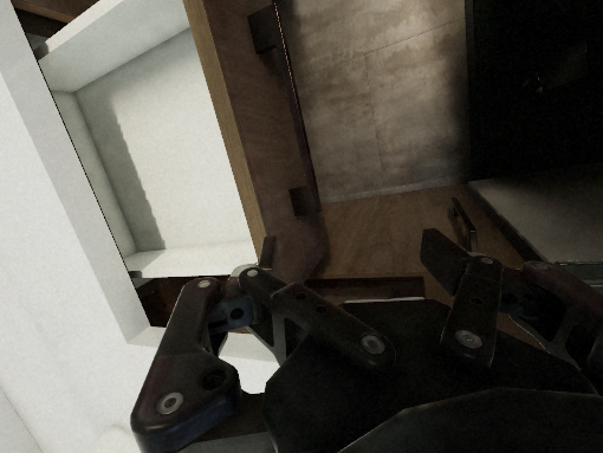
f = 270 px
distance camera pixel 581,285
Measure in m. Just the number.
0.097
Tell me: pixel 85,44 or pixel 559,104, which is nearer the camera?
pixel 85,44
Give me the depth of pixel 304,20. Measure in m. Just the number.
0.920
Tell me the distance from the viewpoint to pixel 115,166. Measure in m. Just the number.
0.476
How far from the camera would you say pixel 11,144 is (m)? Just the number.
0.310
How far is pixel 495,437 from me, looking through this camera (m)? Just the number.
0.033
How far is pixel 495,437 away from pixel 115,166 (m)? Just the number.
0.582
